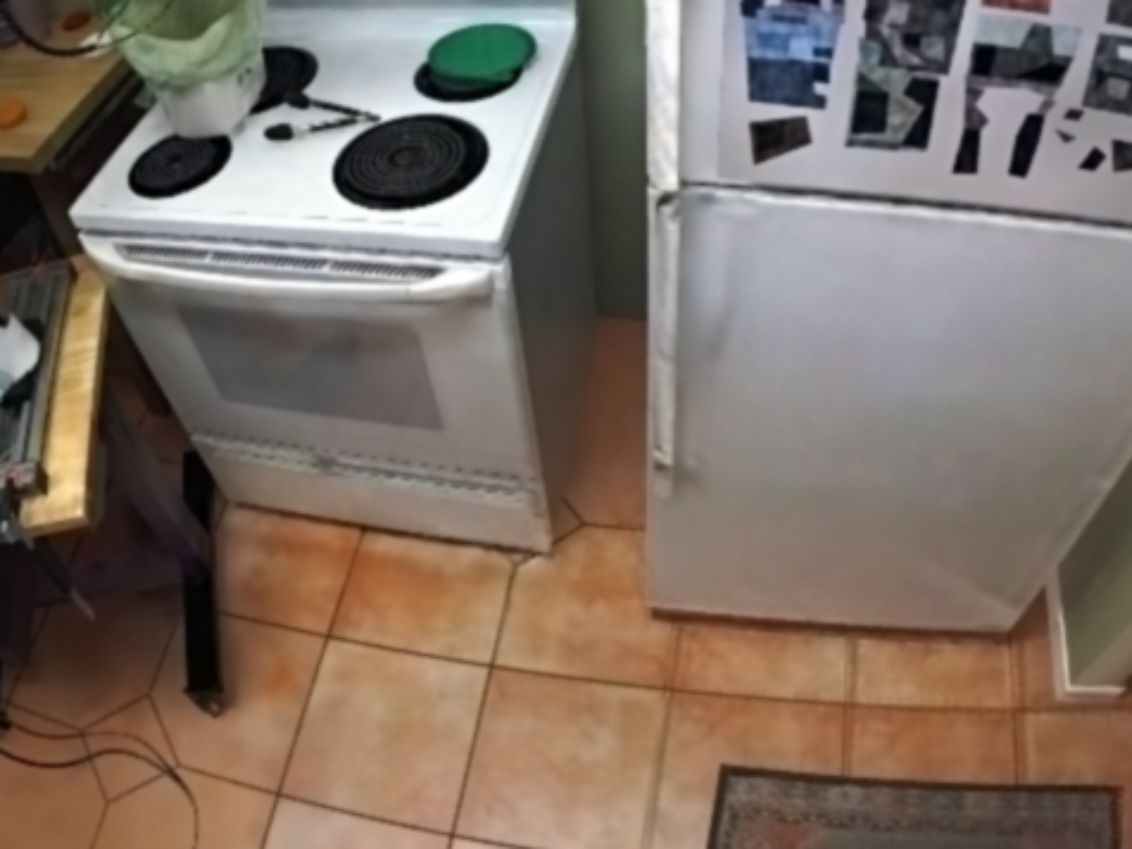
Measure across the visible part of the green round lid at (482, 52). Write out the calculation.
Actual span: about 19.2 cm
Edge pixels: (428, 52), (534, 52)
Span in the image = 534 - 428 = 106 px
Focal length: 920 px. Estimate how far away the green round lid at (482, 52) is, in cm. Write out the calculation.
Distance = focal length * actual span / span in the image = 920 * 19.2 / 106 = 166.6 cm
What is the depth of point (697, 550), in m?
1.524
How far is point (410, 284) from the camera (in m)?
1.289
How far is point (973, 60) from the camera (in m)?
0.803
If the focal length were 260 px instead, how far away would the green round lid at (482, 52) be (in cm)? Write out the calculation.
Distance = focal length * actual span / span in the image = 260 * 19.2 / 106 = 47.1 cm
